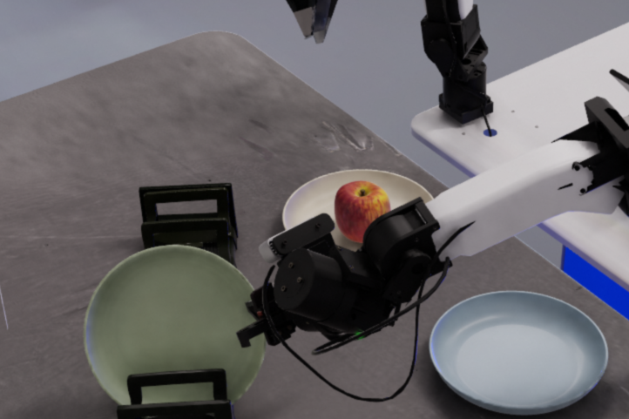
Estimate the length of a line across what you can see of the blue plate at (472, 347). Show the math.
Physical span ≈ 19.8 cm
Opposite edges: (429, 352), (608, 352)
Apparent span = 608 - 429 = 179 px
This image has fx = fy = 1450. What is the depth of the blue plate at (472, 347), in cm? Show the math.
Depth = focal length · physical span / apparent span = 1450 · 19.8 / 179 = 160.4 cm
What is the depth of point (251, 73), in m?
2.170
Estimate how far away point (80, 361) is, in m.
1.665
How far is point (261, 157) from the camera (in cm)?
199.0
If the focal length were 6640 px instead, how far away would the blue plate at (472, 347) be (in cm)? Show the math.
Depth = focal length · physical span / apparent span = 6640 · 19.8 / 179 = 734.5 cm
